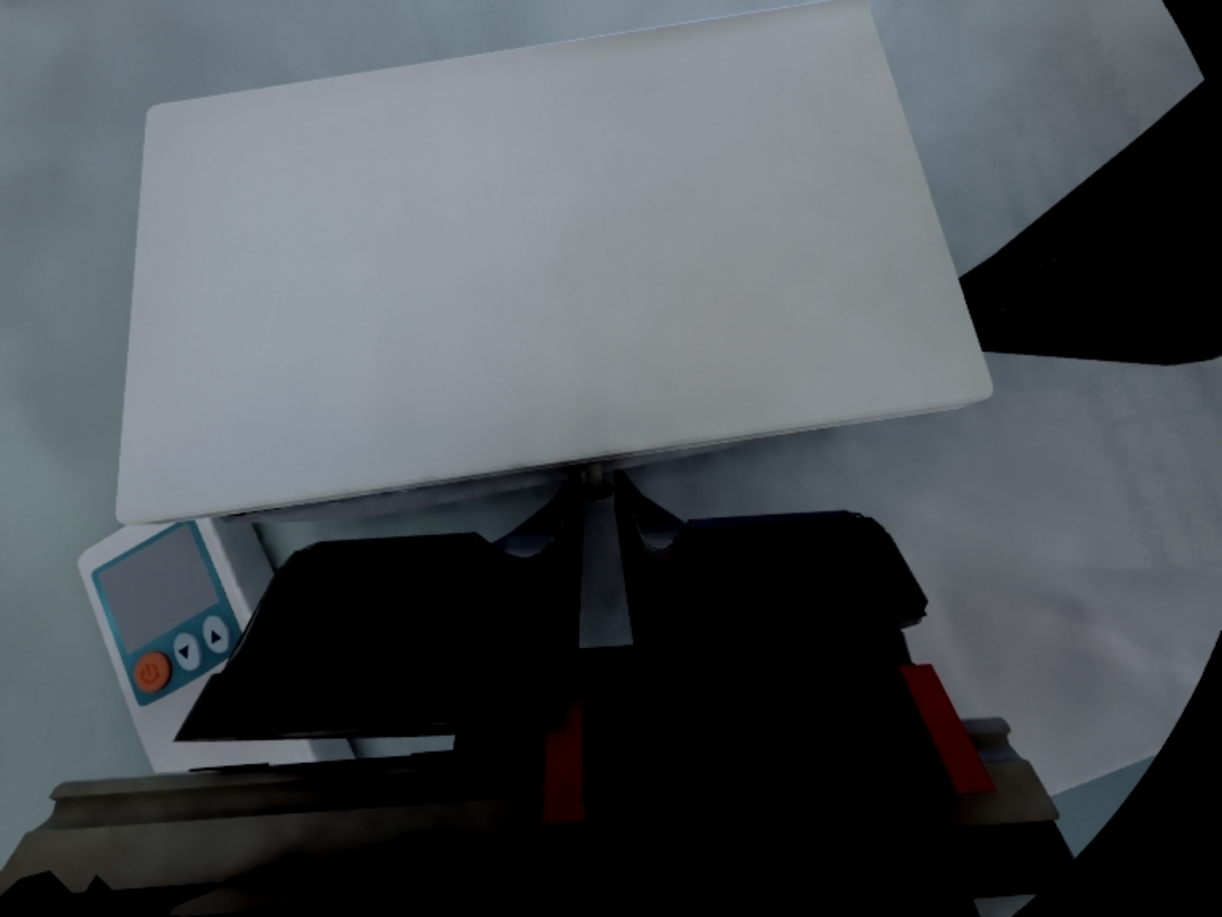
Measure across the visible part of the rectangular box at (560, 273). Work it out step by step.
Physical size: about 24.4 cm
Edge pixels: (129, 341), (936, 215)
Size in the image = sqrt((936 - 129)^2 + (341 - 215)^2) = 817 px
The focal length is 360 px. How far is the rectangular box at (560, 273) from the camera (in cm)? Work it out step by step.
Depth = focal length * physical size / size in the image = 360 * 24.4 / 817 = 10.8 cm
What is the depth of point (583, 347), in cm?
10.5
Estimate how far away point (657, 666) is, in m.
0.029
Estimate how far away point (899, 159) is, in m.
0.111
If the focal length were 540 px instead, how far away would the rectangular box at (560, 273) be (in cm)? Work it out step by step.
Depth = focal length * physical size / size in the image = 540 * 24.4 / 817 = 16.1 cm
